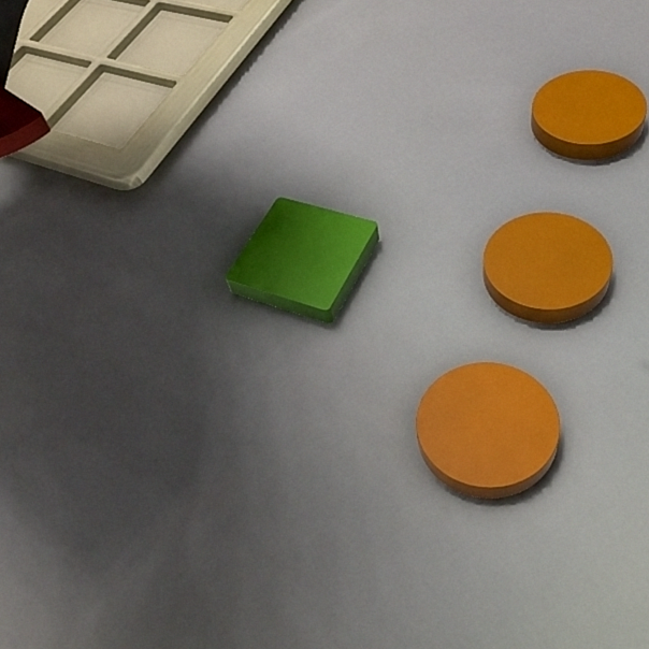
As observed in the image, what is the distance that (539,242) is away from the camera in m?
0.163

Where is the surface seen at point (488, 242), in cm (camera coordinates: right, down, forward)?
(3.4, -1.7, 16.5)

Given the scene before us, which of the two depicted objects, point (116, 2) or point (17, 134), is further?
point (116, 2)

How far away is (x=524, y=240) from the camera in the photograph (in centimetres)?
16.4

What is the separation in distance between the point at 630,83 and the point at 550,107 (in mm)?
20

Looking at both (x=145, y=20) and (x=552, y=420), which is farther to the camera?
(x=145, y=20)

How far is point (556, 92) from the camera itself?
0.187 meters

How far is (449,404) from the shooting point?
0.144m

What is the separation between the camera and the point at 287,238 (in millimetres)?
174

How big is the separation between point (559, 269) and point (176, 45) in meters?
0.130

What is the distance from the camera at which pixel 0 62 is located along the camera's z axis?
175 millimetres

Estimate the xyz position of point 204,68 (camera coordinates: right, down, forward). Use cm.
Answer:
(-3.2, -6.8, 21.2)

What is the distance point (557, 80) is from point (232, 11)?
0.094 metres

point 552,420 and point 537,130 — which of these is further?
point 537,130

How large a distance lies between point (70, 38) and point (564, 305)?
0.168 metres

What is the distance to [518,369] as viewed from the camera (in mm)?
146

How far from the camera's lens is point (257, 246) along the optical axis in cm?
17.4
